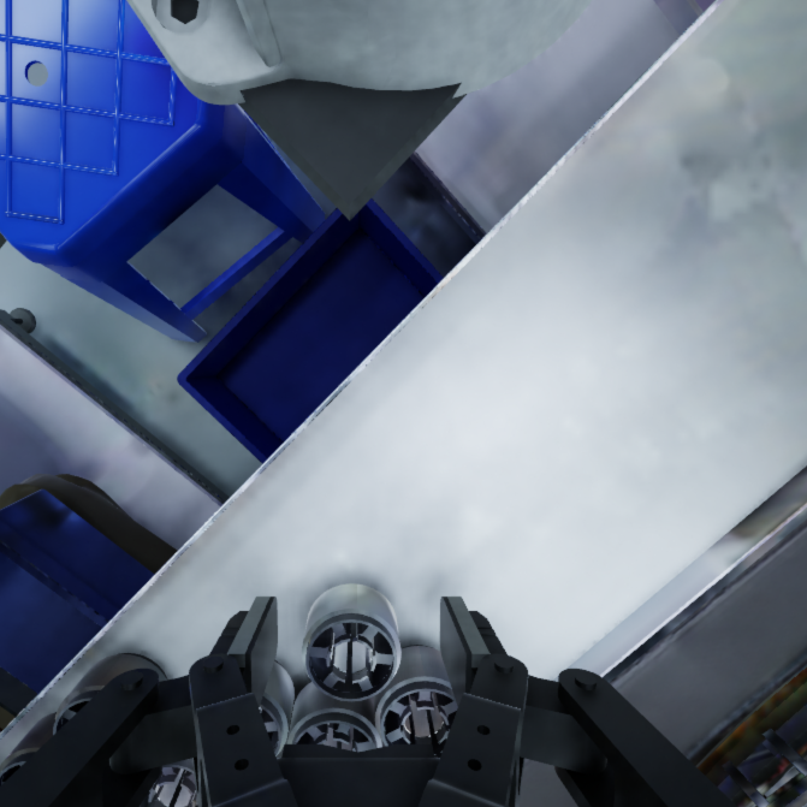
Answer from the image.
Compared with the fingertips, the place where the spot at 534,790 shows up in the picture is lower.
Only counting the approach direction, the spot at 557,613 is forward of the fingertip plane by 0.020 metres.
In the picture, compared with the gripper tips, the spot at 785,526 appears higher.
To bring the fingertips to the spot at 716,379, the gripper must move 0.131 metres to the right, 0.087 metres up and 0.014 metres forward.
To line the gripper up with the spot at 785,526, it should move 0.155 metres to the right and 0.034 metres up.
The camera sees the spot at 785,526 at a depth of 0.162 metres.
